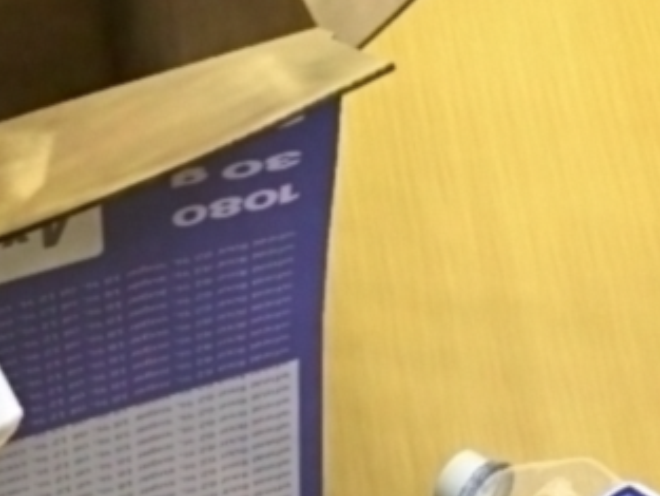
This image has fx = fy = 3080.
Check if the surface at x=260, y=260 is closer to camera than the surface at x=414, y=279.
yes
Check if the surface at x=650, y=165 is closer to camera than the surface at x=237, y=391.
no
what's the real distance the surface at x=441, y=359 to the surface at x=620, y=275
[feet] Leave out the unit.
0.3
Estimate how far from the lens the surface at x=536, y=250 is. [feet] Leave out the unit.
4.1
Is the surface at x=620, y=275 more than 5 feet from where the picture was taken?
no
